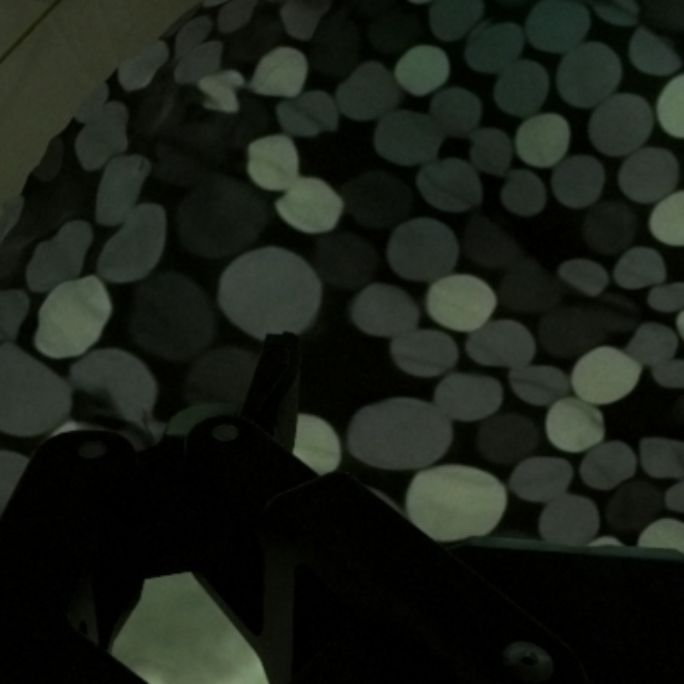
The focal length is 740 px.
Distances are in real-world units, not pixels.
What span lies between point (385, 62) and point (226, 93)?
15.2 cm

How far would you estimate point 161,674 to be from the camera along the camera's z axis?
0.404 m

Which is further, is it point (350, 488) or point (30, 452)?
point (30, 452)

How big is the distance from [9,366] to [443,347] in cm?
39.7

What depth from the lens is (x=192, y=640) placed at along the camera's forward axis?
1.401ft

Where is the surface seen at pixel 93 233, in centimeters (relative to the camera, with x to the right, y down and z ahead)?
(-23.5, -10.3, 70.4)

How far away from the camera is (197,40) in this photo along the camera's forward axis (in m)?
0.705

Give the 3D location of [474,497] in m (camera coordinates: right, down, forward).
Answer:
(0.119, 0.139, 0.664)

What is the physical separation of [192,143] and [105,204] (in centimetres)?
12.3

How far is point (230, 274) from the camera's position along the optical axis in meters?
0.611

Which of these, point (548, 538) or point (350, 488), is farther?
point (548, 538)

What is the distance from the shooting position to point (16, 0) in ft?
4.187

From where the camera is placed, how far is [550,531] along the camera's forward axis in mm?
656

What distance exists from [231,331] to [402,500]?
0.215 metres

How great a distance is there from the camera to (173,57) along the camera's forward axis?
2.382 ft

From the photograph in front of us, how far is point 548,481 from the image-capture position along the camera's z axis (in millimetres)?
653

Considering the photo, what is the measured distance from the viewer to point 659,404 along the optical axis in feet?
2.039

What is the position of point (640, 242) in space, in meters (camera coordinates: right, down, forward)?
(0.231, -0.078, 0.566)

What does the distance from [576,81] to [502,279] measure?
0.505 ft

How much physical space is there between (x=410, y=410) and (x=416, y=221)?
16.6cm
